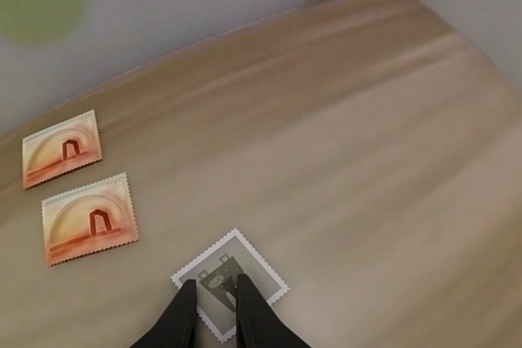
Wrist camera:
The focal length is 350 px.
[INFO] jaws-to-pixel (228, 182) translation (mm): right: 5, up: 20, forward: 38
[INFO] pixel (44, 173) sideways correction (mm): left: 78
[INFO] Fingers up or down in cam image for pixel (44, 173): up
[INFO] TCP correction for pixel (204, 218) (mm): left: 5, up: 11
